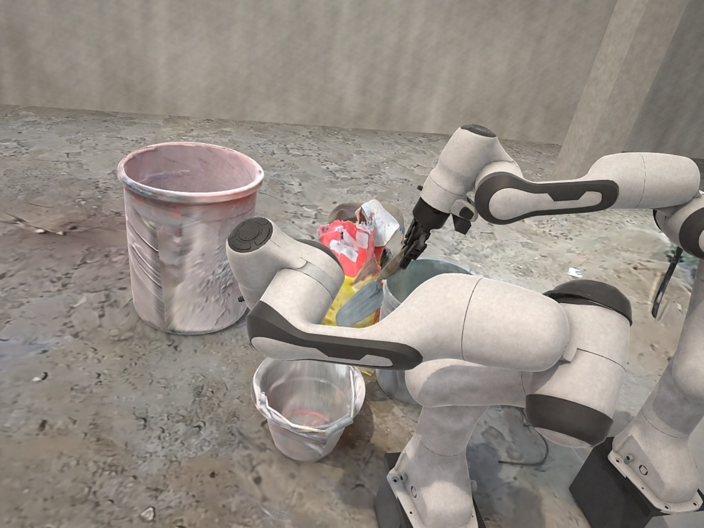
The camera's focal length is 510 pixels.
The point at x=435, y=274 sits 5.5 ft from the camera.
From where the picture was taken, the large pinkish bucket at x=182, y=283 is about 5.2 ft away.
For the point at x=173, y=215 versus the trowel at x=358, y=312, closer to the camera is the trowel at x=358, y=312.
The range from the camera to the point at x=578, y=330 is 2.1 ft.
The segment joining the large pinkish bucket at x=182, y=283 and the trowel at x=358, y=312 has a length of 2.1 ft.
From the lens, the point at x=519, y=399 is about 2.6 ft away.
